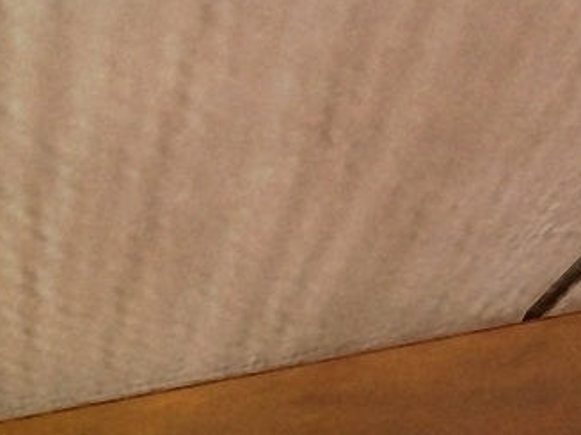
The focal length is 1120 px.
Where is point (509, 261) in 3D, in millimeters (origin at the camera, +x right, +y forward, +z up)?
(36, 184, -7)

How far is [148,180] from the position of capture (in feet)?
0.456

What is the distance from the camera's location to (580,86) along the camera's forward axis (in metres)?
0.136

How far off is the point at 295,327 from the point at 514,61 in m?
0.080

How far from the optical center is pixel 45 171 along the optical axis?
5.24 inches

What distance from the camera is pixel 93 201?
5.57 inches

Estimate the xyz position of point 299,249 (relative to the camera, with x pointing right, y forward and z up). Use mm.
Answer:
(1, 165, -5)

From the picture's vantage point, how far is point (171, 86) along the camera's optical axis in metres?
0.121

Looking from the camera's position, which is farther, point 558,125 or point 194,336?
point 194,336

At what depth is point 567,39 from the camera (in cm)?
12.6

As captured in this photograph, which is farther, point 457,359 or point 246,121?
point 457,359

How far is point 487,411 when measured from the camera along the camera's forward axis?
202mm

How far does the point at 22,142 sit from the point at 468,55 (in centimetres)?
5.1

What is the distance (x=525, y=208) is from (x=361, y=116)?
0.143 ft

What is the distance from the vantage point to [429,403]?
203 mm

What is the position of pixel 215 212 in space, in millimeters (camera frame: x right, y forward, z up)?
(-10, 150, 1)

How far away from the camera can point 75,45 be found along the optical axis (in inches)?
4.41

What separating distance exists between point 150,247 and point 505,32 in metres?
0.060

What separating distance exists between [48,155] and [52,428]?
0.089m
